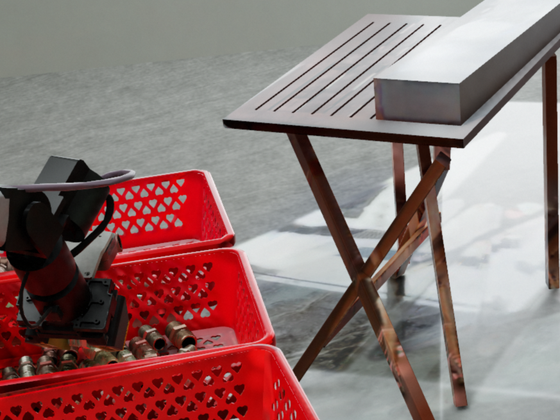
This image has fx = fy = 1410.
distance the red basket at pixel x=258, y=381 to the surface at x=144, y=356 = 0.2 m.
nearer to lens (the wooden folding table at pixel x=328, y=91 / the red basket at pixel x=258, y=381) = The red basket.
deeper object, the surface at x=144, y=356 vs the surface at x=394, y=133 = The surface at x=394, y=133.
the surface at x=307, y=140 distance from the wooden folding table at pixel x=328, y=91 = 0.1 m.
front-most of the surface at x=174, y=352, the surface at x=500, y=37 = The surface at x=174, y=352.
